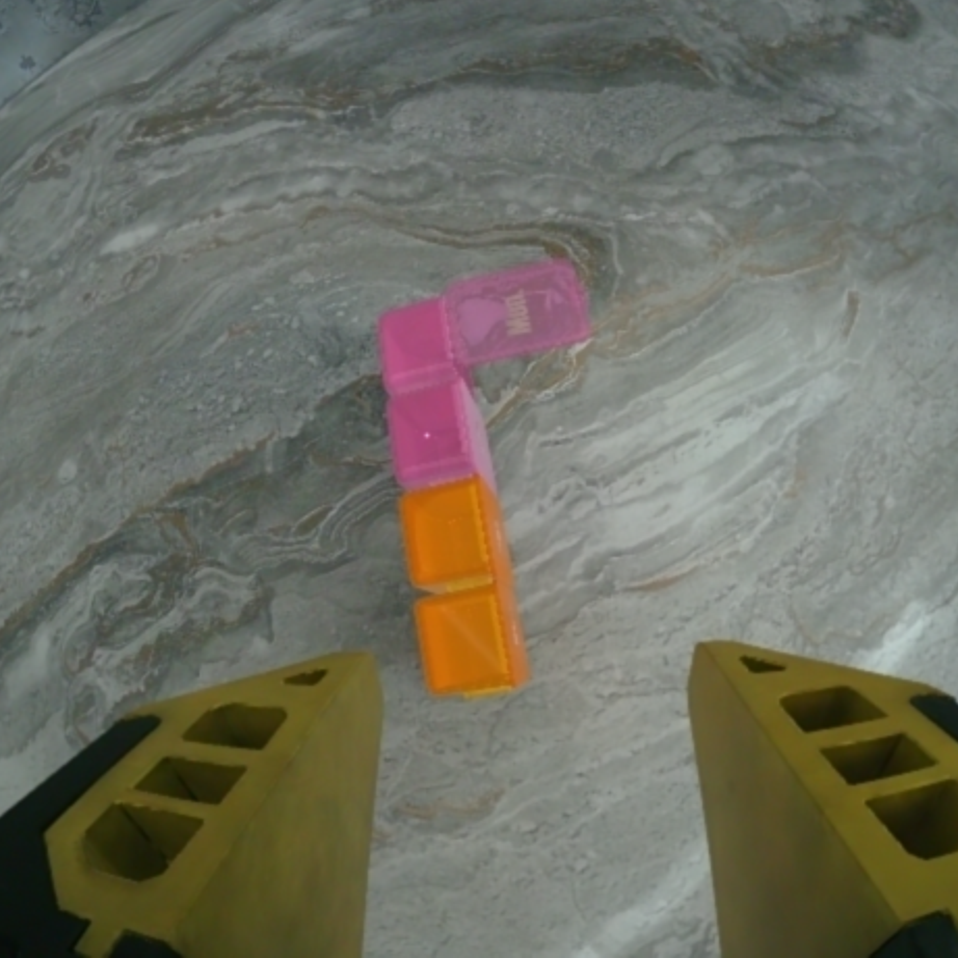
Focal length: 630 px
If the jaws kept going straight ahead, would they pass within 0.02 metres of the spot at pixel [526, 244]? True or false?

False

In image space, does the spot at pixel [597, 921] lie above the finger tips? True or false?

False.

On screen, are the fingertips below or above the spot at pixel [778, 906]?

The fingertips appear above the spot at pixel [778, 906] in the image.

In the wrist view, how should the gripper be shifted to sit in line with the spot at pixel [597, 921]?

Aligning the claw with the spot at pixel [597, 921] in the gripper's own frame takes 0.02 metres right and 0.13 metres down.

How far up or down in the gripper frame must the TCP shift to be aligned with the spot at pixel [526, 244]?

The up/down move of the end effector in its own frame that lines it up with the spot at pixel [526, 244] is 0.04 metres up.

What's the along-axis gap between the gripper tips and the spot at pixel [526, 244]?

The forward offset of the spot at pixel [526, 244] from the gripper's fingertips along the gripper's pointing direction is 0.18 metres.

